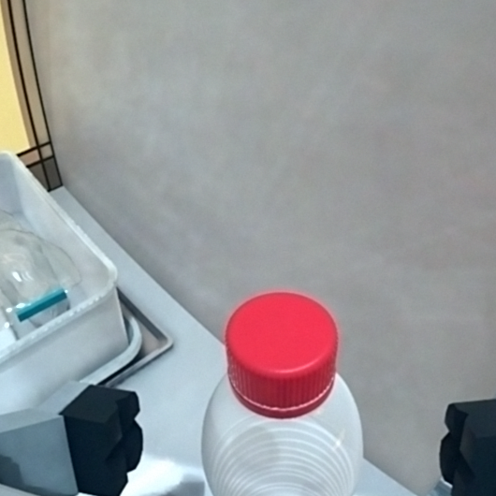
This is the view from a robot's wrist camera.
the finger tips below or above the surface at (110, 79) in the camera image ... below
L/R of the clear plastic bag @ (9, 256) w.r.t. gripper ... left
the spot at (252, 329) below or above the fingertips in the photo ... above
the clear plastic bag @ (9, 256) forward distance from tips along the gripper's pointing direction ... 24.2 centimetres
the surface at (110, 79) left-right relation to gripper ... left
